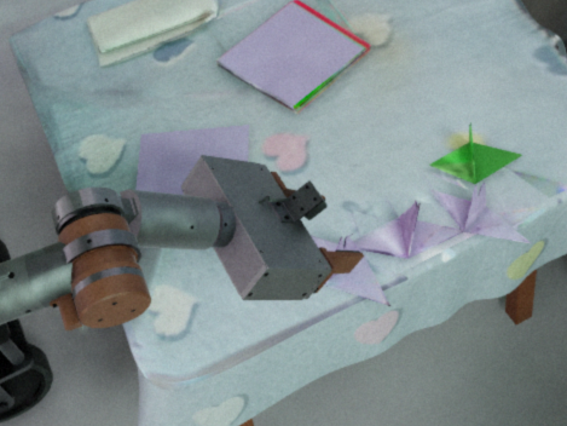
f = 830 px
(1) The spot at <518, 73> vs the spot at <492, 408>, which is nearer the lens?
Solution: the spot at <518, 73>
(2) How much distance separates the camera from the cream folded packet near <191, 0>? Roughly is fine.
Solution: about 1.3 metres
(3) Looking at this photo, would you say the spot at <319, 148> is nearer to the camera than the spot at <417, 383>?
Solution: yes
